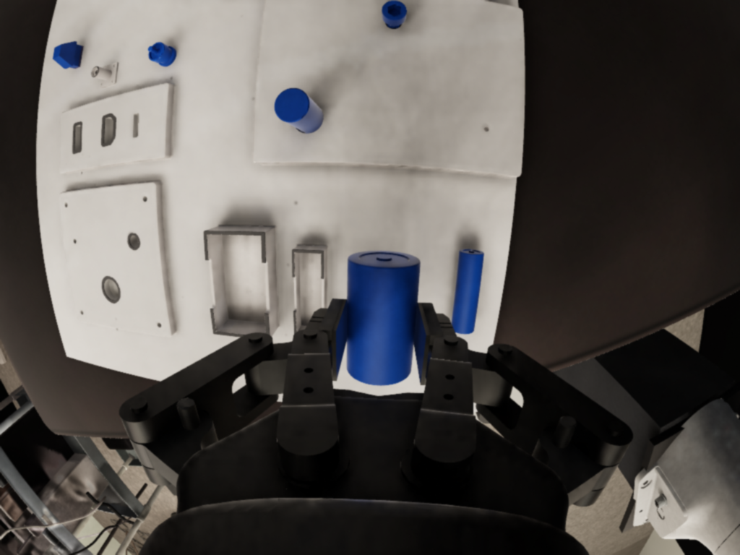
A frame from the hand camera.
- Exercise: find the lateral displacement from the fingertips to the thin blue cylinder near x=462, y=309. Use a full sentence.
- The lateral shift required before the jaws line up with the thin blue cylinder near x=462, y=309 is 4.7 cm right.
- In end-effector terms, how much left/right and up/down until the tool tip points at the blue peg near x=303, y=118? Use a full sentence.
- For a straight-on approach to the blue peg near x=303, y=118, shift the end effector 3.5 cm left and 9.3 cm up.
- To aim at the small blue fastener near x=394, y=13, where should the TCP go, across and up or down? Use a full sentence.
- Along its own axes, the gripper should go toward the small blue fastener near x=394, y=13 by 0.6 cm right and 15.6 cm up.
